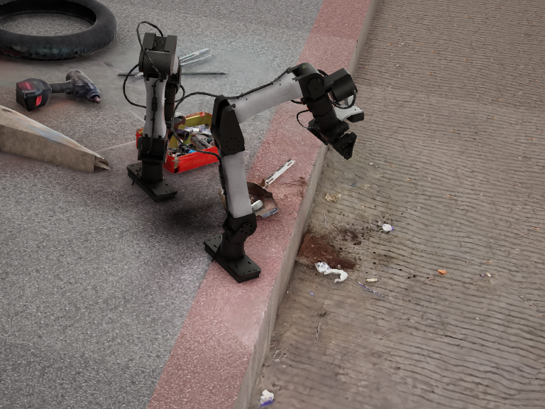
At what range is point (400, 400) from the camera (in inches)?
124.99

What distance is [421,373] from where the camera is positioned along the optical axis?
3273 mm

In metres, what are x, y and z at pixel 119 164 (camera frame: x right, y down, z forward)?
(-0.466, -0.122, 3.718)

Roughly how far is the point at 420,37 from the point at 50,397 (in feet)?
9.955

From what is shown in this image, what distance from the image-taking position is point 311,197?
3860 mm

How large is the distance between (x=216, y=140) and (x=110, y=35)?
148.6 cm

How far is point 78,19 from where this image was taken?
15.341 ft

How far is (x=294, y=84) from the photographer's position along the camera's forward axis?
303.8cm

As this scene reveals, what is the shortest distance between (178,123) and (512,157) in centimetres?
132.4

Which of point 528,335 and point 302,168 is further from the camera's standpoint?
point 302,168

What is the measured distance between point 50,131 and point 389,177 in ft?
3.749

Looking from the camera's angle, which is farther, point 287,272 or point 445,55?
point 445,55

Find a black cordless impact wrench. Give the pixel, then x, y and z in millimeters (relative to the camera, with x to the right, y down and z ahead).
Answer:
[28, 99], at (-788, -338, 3944)

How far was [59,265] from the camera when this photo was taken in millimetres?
3216

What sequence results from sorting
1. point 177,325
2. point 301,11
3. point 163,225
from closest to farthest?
point 177,325, point 163,225, point 301,11

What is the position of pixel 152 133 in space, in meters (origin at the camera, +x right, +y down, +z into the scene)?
(-0.344, -0.205, 3.508)

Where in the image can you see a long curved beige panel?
[14,129]

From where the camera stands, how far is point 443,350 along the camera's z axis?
11.040 ft

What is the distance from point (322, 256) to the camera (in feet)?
12.092
